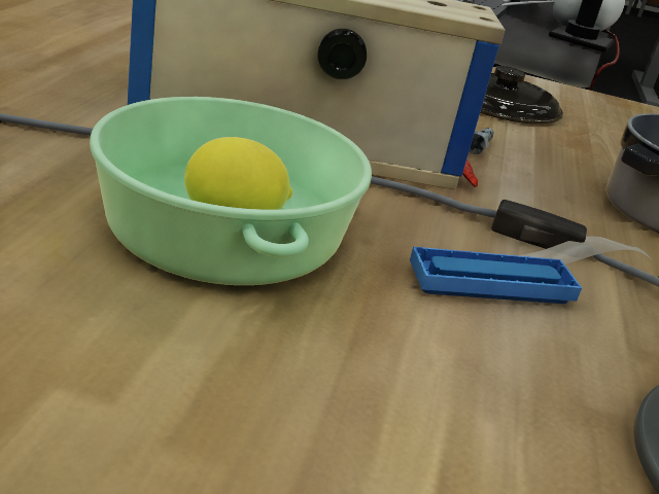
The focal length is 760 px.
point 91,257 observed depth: 16 inches
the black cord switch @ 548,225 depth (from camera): 20 inches
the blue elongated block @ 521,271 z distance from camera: 18 inches
